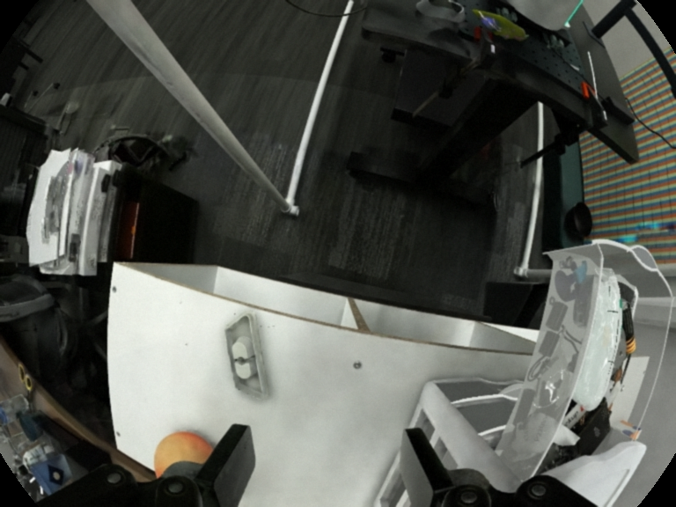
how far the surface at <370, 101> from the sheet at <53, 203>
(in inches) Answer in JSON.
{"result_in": 50.8}
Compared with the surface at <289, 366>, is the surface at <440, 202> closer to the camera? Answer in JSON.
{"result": false}
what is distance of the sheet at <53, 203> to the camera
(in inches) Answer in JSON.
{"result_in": 16.3}
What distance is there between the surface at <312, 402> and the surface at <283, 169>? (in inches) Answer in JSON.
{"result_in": 40.7}
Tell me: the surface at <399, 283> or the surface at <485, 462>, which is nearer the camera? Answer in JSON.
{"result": "surface at <485, 462>"}
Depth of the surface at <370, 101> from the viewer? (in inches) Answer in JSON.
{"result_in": 44.7}
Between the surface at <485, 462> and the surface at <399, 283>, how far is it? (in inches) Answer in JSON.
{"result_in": 39.1}
